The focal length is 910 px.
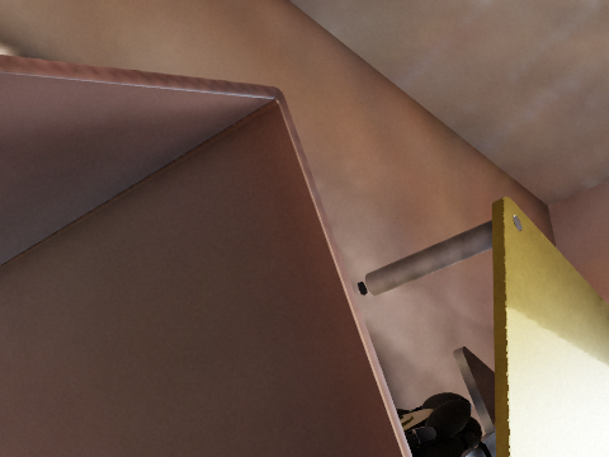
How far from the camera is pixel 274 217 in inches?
17.70

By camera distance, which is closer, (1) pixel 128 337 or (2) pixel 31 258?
(1) pixel 128 337

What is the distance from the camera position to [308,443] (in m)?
0.45

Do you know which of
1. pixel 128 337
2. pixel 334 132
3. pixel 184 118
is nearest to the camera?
pixel 184 118

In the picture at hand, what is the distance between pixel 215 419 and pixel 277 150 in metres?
0.14

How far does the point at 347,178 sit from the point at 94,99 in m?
0.72

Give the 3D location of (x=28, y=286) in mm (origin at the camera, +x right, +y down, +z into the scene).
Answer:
(-163, 34, 548)

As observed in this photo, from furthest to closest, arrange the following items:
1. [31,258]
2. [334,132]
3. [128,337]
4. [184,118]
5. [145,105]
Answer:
[334,132] → [31,258] → [128,337] → [184,118] → [145,105]

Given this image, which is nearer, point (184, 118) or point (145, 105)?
point (145, 105)

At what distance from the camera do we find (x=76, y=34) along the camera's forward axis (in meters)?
0.81

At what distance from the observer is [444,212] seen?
1239 mm

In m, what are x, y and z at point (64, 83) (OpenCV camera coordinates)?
(-0.089, -0.054, 0.343)

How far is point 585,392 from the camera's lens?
0.65 meters

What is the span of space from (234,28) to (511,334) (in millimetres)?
548

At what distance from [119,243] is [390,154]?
713mm

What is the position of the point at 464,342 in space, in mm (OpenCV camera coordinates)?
(202, 143, 1146)

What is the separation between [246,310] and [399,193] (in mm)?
717

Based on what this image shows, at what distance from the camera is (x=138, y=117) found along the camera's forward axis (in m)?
0.40

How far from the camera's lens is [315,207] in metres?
0.44

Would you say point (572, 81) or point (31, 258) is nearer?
point (31, 258)

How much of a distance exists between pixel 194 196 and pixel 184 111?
0.07 meters

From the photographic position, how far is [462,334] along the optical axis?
3.768 ft

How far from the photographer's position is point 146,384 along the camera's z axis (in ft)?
1.65
